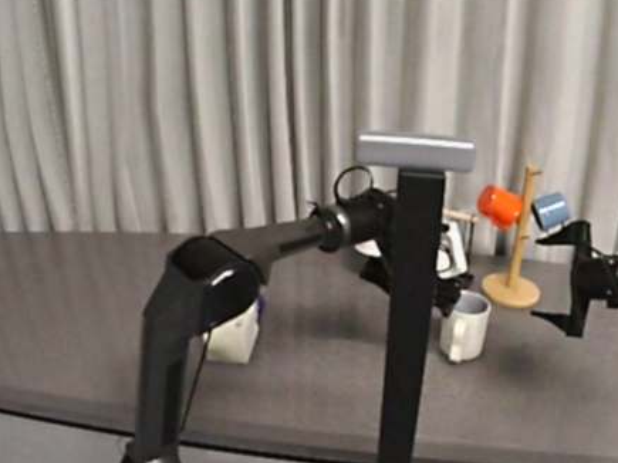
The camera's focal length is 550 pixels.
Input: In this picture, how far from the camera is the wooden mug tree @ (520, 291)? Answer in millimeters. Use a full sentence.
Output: The camera sees the wooden mug tree @ (520, 291) at a depth of 1129 mm.
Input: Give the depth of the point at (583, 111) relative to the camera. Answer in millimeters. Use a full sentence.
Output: The distance from the camera to the point at (583, 111) is 1181 mm.
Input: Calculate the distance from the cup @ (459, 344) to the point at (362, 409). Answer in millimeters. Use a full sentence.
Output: A straight line from the cup @ (459, 344) to the point at (362, 409) would be 203 mm long.
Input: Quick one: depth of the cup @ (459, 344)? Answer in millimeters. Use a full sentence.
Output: By my estimate, the cup @ (459, 344) is 891 mm from the camera.
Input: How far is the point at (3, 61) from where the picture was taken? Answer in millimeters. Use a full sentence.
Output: From the lens, the point at (3, 61) is about 1313 mm away.
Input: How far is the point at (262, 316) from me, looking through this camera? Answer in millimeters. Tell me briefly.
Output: The point at (262, 316) is at a depth of 1078 mm.
